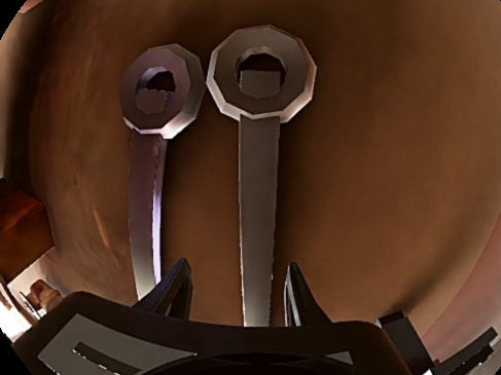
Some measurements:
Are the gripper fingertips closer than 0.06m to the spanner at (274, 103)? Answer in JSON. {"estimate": false}
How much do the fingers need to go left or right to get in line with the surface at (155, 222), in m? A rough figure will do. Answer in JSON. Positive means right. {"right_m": -0.07}
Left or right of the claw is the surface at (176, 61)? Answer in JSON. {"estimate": "left"}
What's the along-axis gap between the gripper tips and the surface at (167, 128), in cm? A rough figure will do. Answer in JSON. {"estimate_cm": 6}
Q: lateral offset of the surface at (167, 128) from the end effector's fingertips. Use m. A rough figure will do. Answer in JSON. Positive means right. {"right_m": -0.05}
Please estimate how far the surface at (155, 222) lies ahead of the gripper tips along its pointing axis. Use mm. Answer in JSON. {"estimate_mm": 39}
